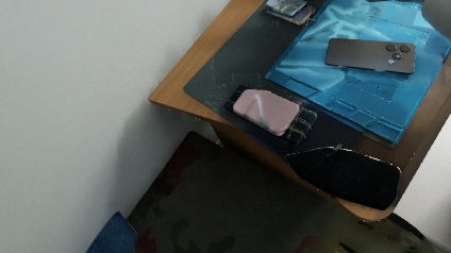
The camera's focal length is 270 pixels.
Tell me how wide the black pouch at (347,170) is.
a) 51 millimetres b) 91 millimetres
Answer: b
Tell me how wide the pink phone at (281,114) is.
a) 112 millimetres b) 79 millimetres
Answer: b
how far between the dark desk mat at (229,71) and the blue silicone mat at (372,94)
a) 579 millimetres b) 1976 millimetres c) 1070 millimetres d) 314 millimetres
Answer: d
Along whichever side is longest, how long is the pink phone at (281,114)?
a) 123 millimetres b) 76 millimetres
Answer: a
I need to know which is nearer the camera, the dark desk mat at (229,71) or the blue silicone mat at (372,94).
a) the blue silicone mat b) the dark desk mat
Answer: a
Let me check the distance from the black pouch at (347,170) to the pink phone at (281,114).
a) 157 millimetres b) 612 millimetres c) 310 millimetres d) 79 millimetres
Answer: a
